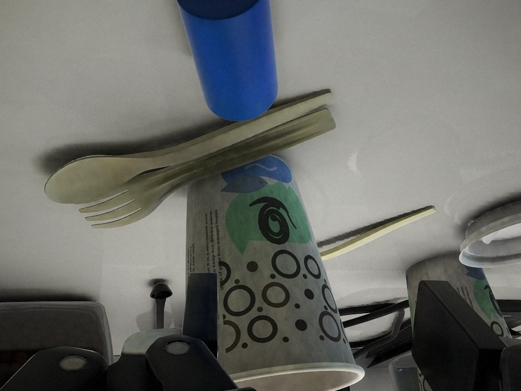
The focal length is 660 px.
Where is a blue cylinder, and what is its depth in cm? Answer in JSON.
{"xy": [223, 44], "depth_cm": 21.1}
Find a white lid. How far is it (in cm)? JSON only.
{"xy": [510, 239], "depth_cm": 49.9}
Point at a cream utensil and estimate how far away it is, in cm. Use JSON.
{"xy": [372, 236], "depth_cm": 44.6}
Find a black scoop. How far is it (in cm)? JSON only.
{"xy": [163, 291], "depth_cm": 50.4}
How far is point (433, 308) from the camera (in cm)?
15.4
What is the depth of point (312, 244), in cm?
32.6
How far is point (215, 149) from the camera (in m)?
0.31
